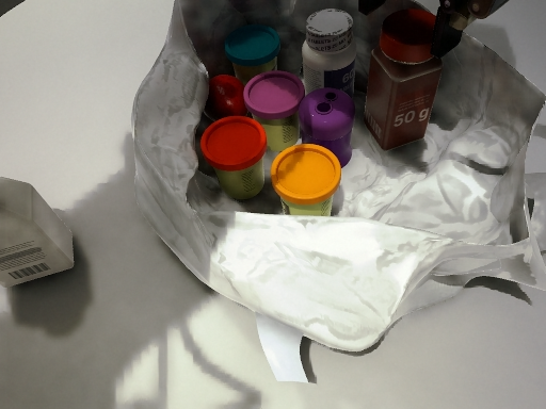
Determine the distance from the spot at (388, 173) to the brown bottle seen at (400, 96).
[A] 3.8 cm
[B] 6.6 cm
B
Please give distance of the spot at (391, 393) from the spot at (318, 100).
[A] 21.7 cm
[B] 43.8 cm
[C] 88.7 cm
A
How far into the scene is the brown bottle seen at (400, 96), counting from the camera?
[A] 11.8 cm
[B] 36.0 cm
[C] 6.8 cm
[D] 20.6 cm
B
Find the distance between the spot at (318, 100) and the camera.
[A] 64.5 cm
[B] 36.9 cm
B
Guess how far the spot at (460, 217) is from the lens.
[A] 71.1 cm
[B] 20.6 cm
[C] 31.1 cm
[D] 47.0 cm
C
Looking at this photo, what's the depth of the spot at (289, 16)?
[A] 41.4 cm
[B] 27.3 cm
A
Guess how far the spot at (217, 381) is from the lens.
[A] 31.7 cm
[B] 16.7 cm
A
